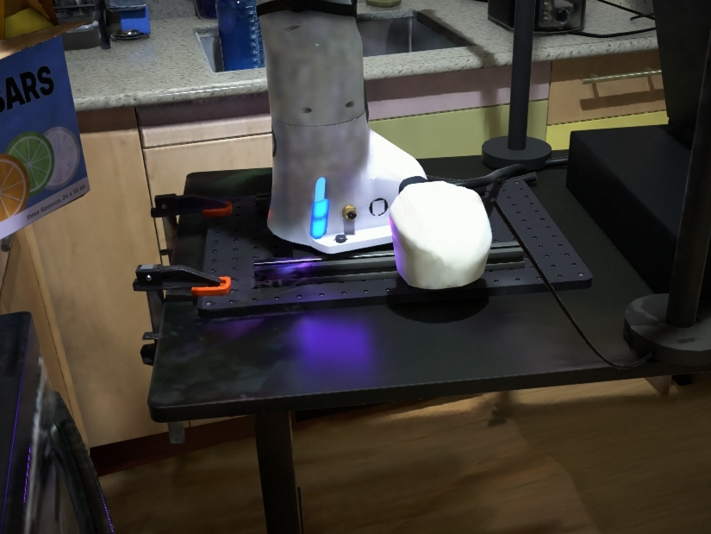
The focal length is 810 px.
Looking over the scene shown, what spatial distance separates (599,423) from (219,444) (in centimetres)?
89.7

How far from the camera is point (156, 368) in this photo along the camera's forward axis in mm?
832

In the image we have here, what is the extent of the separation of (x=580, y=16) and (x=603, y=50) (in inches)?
4.68

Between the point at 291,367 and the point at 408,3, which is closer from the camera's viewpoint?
the point at 291,367

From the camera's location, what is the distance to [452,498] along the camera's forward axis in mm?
1728

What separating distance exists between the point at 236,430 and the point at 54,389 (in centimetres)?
56.3

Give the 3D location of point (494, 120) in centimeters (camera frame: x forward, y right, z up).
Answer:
(162.9, 27.9, 29.4)

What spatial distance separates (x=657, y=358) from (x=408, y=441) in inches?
45.01

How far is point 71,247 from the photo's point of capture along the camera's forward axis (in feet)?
4.96

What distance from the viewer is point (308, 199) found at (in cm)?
93.8

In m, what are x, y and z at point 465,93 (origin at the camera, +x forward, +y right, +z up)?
(1.586, 0.216, 0.338)

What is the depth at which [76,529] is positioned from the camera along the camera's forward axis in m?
0.71

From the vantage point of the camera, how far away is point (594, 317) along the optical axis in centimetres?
88.9

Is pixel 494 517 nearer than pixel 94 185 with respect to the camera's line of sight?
No

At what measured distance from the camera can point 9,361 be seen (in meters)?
0.61

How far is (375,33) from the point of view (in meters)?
1.95

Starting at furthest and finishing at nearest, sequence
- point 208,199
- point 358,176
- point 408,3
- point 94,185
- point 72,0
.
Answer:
point 408,3
point 72,0
point 94,185
point 208,199
point 358,176
